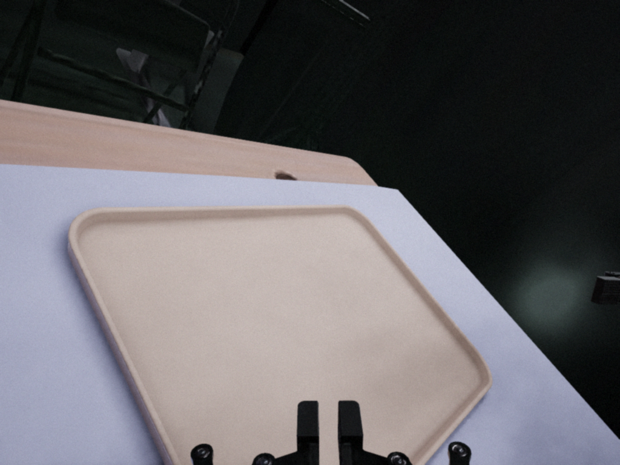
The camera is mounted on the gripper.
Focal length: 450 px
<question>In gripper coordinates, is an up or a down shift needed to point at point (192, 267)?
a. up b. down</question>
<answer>b</answer>
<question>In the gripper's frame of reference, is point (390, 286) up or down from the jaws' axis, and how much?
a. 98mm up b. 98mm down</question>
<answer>b</answer>
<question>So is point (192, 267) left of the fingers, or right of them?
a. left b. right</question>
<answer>a</answer>
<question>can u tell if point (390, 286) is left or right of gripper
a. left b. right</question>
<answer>b</answer>
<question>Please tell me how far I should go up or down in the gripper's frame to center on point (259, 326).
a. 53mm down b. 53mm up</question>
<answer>a</answer>
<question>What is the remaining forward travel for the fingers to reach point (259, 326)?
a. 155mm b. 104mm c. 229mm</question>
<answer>a</answer>
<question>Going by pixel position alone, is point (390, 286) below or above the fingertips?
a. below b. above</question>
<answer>b</answer>
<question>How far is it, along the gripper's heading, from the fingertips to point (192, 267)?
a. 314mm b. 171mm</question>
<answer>b</answer>
